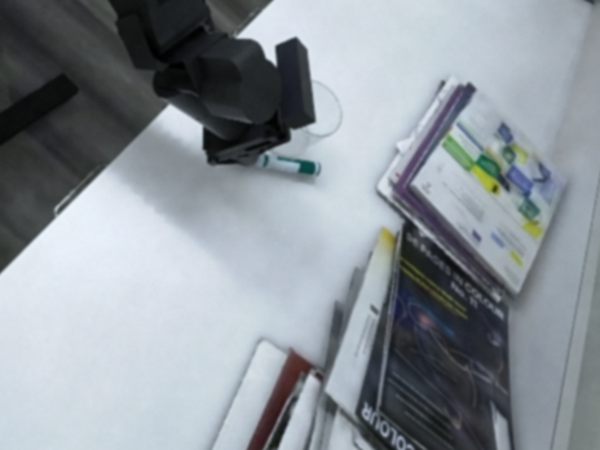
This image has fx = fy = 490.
From this vantage point, how far off is the dark magazine at (420, 375)? Answer in a sentence. -> From the viewpoint of this photo, the dark magazine at (420, 375) is 60.2 centimetres away.
Estimate depth: point (40, 189). Answer in a sentence. -> The scene depth at point (40, 189) is 129.7 centimetres.
Camera distance of point (507, 87)? Answer in a sentence. -> The range from the camera to point (507, 87) is 96.2 centimetres.
Which is at less depth: point (22, 61) or point (585, 51)? Answer in a sentence. -> Of the two, point (22, 61) and point (585, 51), the one nearest the camera is point (585, 51).
which is deeper point (35, 281) or point (287, 38)
Answer in a sentence. -> Of point (35, 281) and point (287, 38), the more distant from the viewpoint is point (287, 38).
Estimate the distance between the camera and point (441, 4). Answer in a sentence. -> As far as I can tell, point (441, 4) is 94.3 centimetres from the camera.
So how far is point (40, 189) from point (507, 87)? Answer in a sentence. -> Taking depth into account, point (40, 189) and point (507, 87) are 118.4 centimetres apart.
